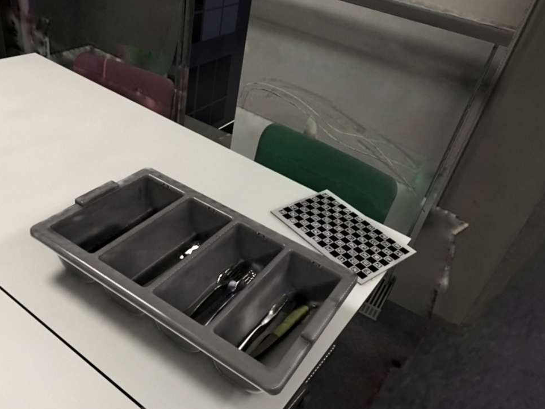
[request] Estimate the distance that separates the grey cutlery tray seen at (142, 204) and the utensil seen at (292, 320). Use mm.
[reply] 434 mm
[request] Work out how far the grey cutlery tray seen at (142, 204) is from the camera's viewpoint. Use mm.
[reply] 1046 mm
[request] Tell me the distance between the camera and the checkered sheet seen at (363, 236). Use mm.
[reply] 1146 mm
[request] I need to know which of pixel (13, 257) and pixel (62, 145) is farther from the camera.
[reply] Pixel (62, 145)
